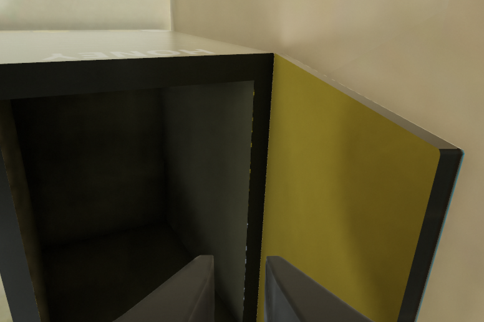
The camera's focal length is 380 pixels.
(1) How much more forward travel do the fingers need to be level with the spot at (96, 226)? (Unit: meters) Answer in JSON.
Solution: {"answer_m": 0.166}
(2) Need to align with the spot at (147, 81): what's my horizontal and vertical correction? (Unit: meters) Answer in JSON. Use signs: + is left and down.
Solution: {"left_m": 0.029, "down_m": -0.032}
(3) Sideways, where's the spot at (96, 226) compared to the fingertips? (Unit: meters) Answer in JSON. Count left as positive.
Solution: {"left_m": 0.094}
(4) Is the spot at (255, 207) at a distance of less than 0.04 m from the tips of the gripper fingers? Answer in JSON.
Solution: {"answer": false}
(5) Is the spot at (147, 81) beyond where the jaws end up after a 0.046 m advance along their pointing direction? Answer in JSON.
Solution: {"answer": true}
